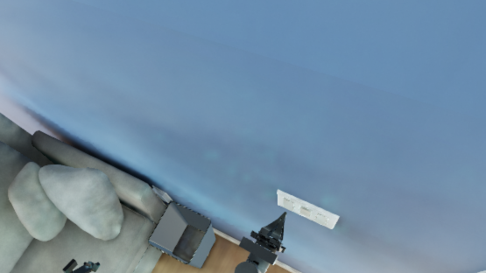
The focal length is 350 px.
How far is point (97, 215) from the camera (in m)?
1.658
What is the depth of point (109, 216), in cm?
170.5
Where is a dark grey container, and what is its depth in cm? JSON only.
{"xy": [176, 229], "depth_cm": 209.1}
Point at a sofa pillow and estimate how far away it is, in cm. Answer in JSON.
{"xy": [90, 205], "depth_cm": 163.4}
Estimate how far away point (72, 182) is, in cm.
162.3
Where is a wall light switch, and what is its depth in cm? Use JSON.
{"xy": [331, 223], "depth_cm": 91.3}
